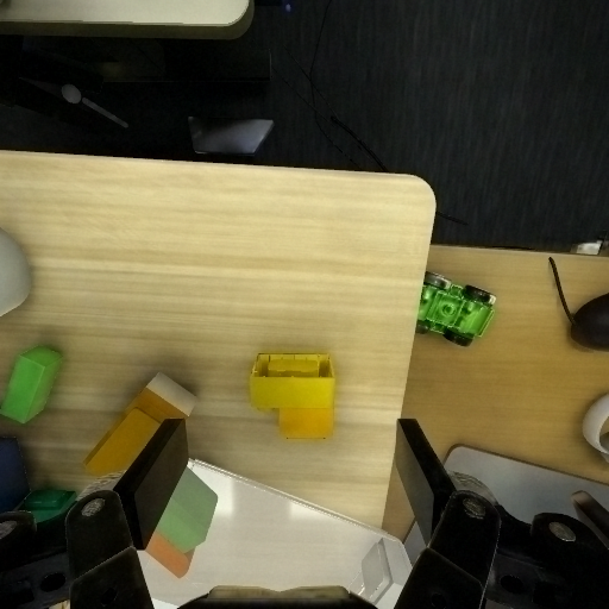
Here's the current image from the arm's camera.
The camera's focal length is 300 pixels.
What's the 3D distance the yellow block seen at column 307, row 372 to pixel column 201, row 7 in cm? Leave out the unit. Answer: 25.3
Compute the depth of the yellow block seen at column 307, row 372 in camera coordinates. [cm] Leave out the unit. Answer: 17.8
Camera distance of the green toy car seen at column 460, row 327 in cm? Leave out the unit. Answer: 31.5
Is pixel column 49, row 212 more distant from the camera than 9 centimetres? Answer: Yes.
